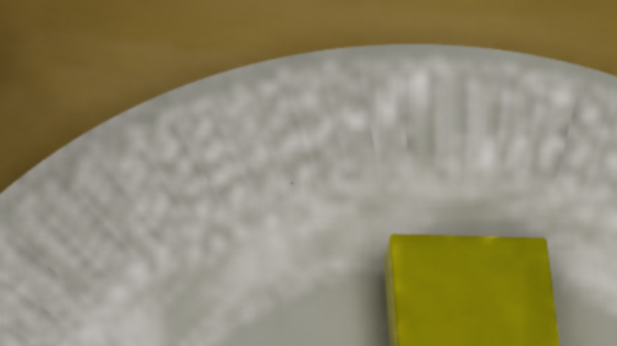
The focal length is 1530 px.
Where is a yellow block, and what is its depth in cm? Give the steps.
Position in the image: (452, 293)
Edges: (387, 309), (555, 312)
Size in the image = √((555 - 387)² + (312 - 309)²) = 168 px
Real size ≈ 3.2 cm
Depth = focal length · real size / size in the image = 1530 · 3.2 / 168 = 29.1 cm
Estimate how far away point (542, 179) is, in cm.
31.2
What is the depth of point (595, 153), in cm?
31.4
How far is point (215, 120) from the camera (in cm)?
30.5
